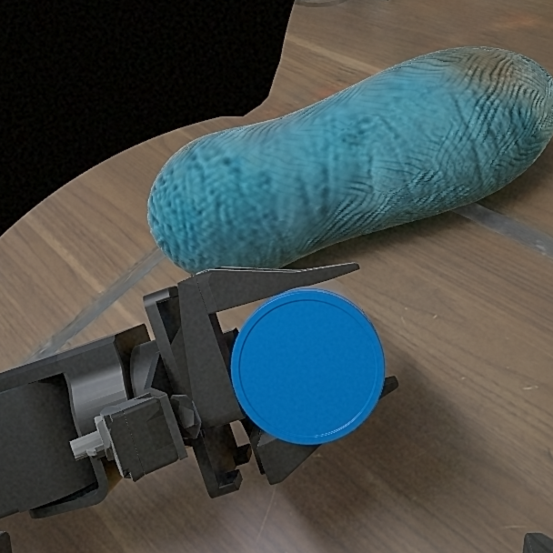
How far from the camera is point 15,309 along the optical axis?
608mm

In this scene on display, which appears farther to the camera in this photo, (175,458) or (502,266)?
(502,266)

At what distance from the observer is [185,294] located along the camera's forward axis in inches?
12.11

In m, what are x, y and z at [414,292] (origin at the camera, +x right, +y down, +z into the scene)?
(0.103, 0.012, 0.490)

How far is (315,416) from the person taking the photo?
0.269 meters

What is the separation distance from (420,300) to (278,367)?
240 millimetres

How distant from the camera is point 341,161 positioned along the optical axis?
46.3 cm

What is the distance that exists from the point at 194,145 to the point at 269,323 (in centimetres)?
27.3

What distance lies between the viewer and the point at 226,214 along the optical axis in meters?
0.469

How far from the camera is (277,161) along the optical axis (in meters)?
0.472

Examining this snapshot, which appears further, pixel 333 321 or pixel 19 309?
pixel 19 309

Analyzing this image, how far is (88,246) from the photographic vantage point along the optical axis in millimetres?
630

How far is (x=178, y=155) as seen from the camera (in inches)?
19.88

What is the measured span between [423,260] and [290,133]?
0.461 feet

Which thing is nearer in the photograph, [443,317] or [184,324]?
[184,324]

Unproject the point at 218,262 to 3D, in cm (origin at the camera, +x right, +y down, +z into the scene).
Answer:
(-4.2, -1.0, 48.6)

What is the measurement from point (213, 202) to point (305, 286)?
0.174 m
